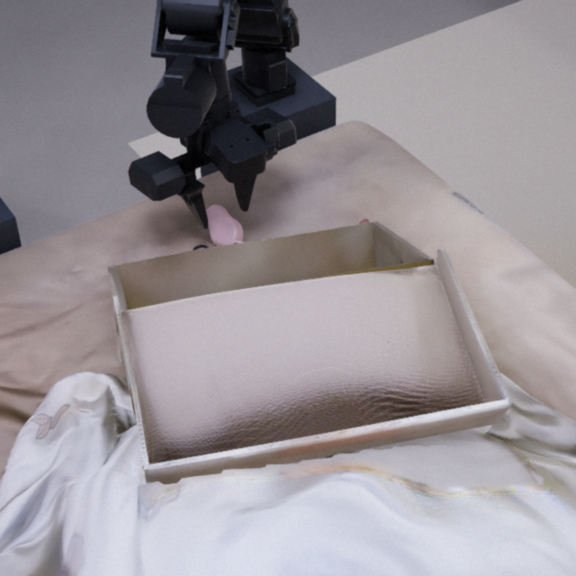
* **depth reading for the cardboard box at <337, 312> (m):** 1.09
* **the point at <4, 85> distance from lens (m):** 2.52
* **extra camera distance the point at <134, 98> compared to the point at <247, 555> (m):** 1.64
